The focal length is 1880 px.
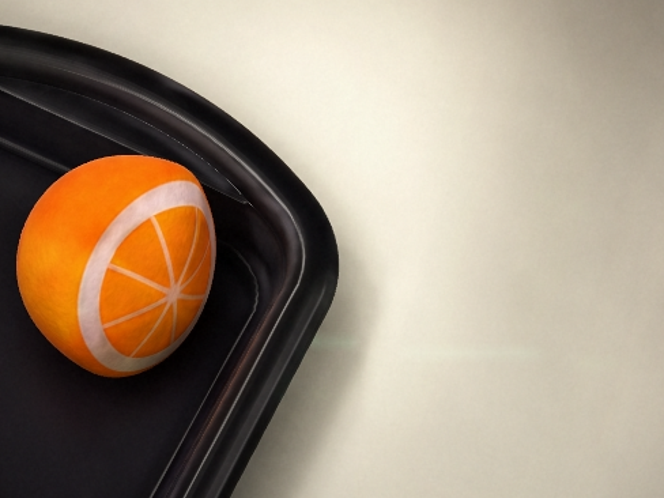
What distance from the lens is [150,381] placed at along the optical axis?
1.697ft

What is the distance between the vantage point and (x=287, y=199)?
0.514 meters

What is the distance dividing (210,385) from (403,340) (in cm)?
5.7

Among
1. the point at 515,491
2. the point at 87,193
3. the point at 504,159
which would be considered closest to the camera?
the point at 87,193

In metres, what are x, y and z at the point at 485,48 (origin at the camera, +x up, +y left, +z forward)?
(0.062, -0.047, 0.581)

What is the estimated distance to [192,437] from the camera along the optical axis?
20.08 inches

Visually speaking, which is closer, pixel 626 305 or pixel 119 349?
pixel 119 349

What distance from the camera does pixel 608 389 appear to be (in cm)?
53.4

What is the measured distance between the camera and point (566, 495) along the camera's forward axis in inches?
20.42

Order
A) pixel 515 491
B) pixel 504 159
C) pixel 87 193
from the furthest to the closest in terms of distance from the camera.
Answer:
pixel 504 159 → pixel 515 491 → pixel 87 193

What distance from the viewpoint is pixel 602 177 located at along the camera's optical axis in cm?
56.5

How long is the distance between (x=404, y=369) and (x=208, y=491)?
8.0 centimetres

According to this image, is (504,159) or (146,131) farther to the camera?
(504,159)

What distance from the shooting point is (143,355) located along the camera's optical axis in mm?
500

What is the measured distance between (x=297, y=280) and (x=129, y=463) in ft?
0.219

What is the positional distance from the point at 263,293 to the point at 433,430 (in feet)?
0.202

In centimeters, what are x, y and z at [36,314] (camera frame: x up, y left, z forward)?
(-1.7, 7.7, 48.8)

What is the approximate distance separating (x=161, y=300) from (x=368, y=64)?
0.121 metres

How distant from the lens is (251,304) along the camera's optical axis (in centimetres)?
53.1

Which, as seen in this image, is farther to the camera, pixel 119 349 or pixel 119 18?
pixel 119 18

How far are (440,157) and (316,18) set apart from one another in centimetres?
5.9

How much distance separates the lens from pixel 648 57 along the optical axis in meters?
0.586

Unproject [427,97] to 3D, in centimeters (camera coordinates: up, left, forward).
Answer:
(4.6, -2.9, 57.1)
